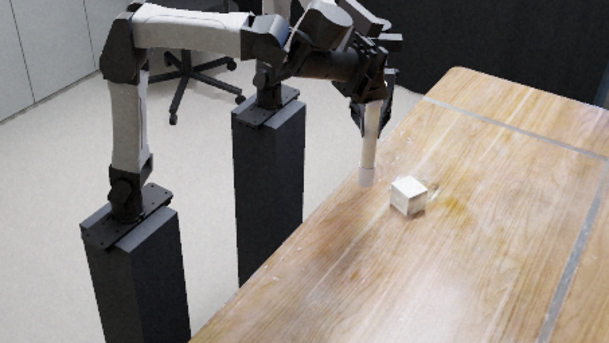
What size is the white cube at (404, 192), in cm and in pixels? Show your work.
Actual size ~ 8.1 cm
Edges: (393, 183), (423, 208)
Size in the image = sqrt((423 - 393)**2 + (208 - 183)**2) = 39 px
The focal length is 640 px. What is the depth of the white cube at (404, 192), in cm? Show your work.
Distance = focal length * actual size / size in the image = 640 * 8.1 / 39 = 132.9 cm
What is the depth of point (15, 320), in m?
2.153
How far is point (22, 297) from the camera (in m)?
2.235
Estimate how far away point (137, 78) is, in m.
1.076
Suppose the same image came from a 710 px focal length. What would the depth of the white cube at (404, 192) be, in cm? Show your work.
Distance = focal length * actual size / size in the image = 710 * 8.1 / 39 = 147.5 cm
